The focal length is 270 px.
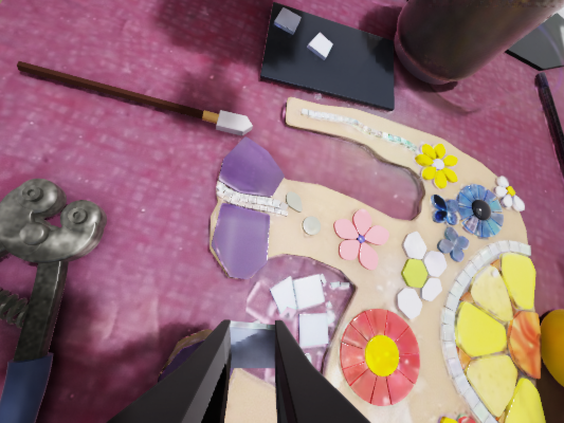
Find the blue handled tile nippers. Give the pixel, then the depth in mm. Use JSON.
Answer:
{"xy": [21, 238], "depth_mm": 133}

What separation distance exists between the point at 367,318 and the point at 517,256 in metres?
0.153

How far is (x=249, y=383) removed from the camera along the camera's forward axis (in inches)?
6.31

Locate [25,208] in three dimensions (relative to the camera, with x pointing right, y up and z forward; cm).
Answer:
(-14.4, 0.2, 14.0)

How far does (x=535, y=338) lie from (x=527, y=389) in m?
0.039

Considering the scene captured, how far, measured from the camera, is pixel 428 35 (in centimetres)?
23.1

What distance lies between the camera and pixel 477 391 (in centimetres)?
19.9

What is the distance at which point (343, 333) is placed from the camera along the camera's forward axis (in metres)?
0.183

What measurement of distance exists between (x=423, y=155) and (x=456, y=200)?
47 millimetres

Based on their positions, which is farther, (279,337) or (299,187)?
(299,187)

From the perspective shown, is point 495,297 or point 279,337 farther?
point 495,297

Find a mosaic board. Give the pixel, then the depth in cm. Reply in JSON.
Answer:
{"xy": [394, 376], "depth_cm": 18.3}

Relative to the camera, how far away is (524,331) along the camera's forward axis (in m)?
0.221

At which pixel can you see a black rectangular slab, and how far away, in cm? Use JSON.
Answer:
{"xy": [358, 80], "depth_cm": 23.9}

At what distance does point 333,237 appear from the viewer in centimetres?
19.9

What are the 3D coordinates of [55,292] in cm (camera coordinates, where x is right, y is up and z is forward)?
(-12.3, -4.4, 13.7)

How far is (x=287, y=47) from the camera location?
8.94 inches

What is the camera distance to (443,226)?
22.9cm

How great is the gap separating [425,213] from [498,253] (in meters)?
0.074

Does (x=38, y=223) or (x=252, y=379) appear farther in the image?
(x=252, y=379)

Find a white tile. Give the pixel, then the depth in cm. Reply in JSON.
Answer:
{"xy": [322, 49], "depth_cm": 23.2}
